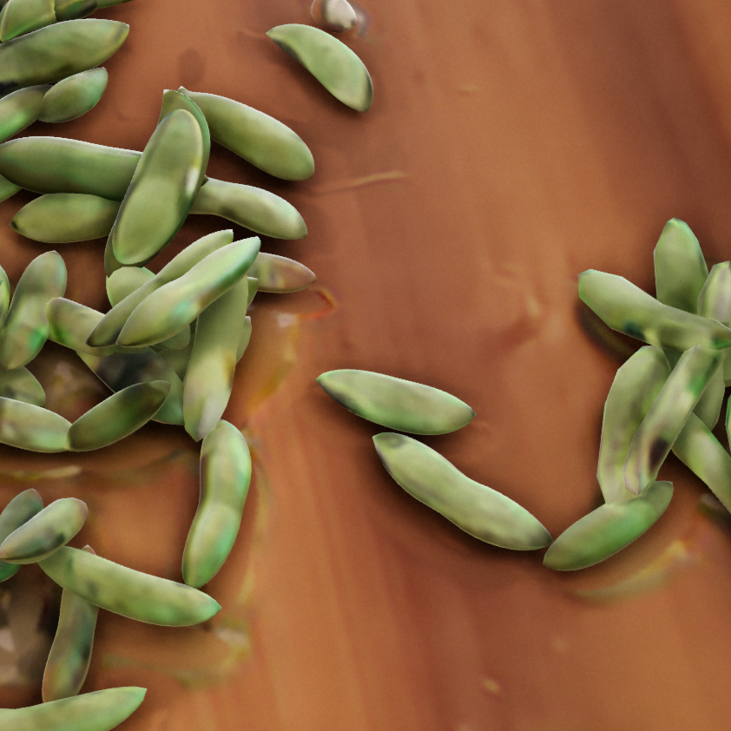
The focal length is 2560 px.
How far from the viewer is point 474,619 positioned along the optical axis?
1.661 feet

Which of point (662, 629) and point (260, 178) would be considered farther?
point (260, 178)

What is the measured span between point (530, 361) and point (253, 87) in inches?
3.68

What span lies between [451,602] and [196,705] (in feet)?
0.179

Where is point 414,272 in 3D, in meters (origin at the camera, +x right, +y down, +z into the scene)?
(0.010, -0.020, 0.549)

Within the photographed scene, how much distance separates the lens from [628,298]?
53.4 centimetres

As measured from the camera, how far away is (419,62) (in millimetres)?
578

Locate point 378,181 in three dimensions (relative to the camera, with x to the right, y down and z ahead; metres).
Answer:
(0.003, -0.040, 0.561)

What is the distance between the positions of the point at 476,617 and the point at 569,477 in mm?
37

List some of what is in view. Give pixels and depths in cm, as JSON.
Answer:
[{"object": "long green pod", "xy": [251, 207], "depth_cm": 54.7}]

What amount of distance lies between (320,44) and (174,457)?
0.106 m

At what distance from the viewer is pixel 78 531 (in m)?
0.506

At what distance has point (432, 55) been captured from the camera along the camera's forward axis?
22.81 inches

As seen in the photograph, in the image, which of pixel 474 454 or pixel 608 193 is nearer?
pixel 474 454

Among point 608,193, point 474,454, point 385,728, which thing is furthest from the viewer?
point 608,193

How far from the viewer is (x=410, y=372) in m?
0.536

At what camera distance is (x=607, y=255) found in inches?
21.69

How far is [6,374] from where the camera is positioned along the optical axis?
1.734 feet
